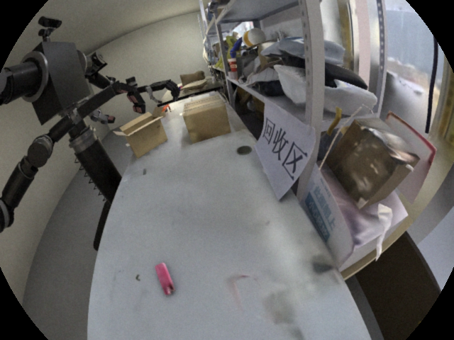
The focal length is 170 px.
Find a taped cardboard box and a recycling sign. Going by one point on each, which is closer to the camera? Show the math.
Taped cardboard box: pixel (210, 125), depth ≈ 72.9 cm
Recycling sign: pixel (286, 155), depth ≈ 44.8 cm
Depths: 44.8 < 72.9
Answer: recycling sign
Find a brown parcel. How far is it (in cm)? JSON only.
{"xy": [369, 141], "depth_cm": 23.8}
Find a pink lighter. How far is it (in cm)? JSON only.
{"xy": [162, 273], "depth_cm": 30.9}
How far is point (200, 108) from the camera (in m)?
0.705
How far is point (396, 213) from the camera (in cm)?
21.9
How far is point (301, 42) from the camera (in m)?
0.334
